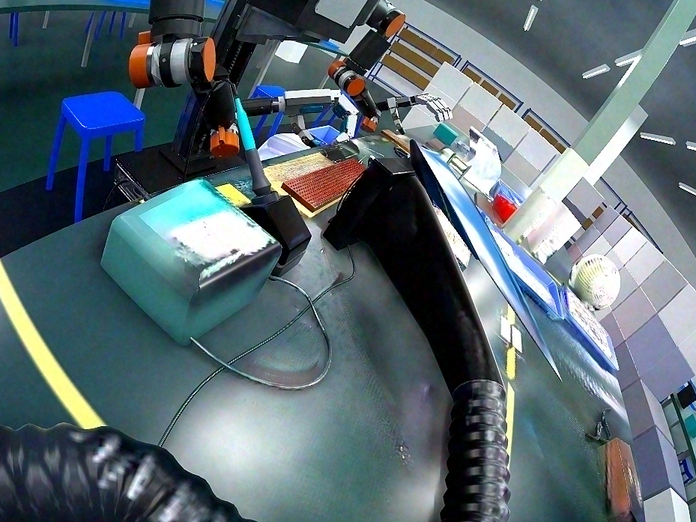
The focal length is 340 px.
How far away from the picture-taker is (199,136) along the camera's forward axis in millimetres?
1106

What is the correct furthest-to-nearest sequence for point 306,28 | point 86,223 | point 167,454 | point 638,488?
point 306,28 > point 638,488 > point 86,223 > point 167,454

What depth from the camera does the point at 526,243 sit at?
52.69 inches

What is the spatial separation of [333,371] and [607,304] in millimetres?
1383

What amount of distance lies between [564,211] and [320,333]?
49.84 inches

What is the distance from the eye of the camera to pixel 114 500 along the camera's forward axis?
0.13 meters

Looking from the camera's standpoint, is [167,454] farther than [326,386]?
No

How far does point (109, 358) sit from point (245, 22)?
3.131ft

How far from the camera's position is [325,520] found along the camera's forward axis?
9.65 inches

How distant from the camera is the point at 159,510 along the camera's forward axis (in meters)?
0.14

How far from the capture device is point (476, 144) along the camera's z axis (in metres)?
1.60

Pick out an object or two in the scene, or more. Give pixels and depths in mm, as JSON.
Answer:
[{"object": "teal solder station", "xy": [213, 248], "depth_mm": 287}, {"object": "red perforated board", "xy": [307, 186], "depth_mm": 608}, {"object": "white desk fan", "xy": [597, 278], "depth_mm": 1174}, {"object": "soldering iron", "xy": [258, 170], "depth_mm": 403}]

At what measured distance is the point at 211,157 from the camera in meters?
1.26

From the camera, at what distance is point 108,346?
0.824ft

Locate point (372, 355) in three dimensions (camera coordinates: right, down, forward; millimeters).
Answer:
(33, 124, 429)

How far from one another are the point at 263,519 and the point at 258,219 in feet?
1.08

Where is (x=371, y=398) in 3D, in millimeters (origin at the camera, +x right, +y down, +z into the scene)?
(29, 165, 377)
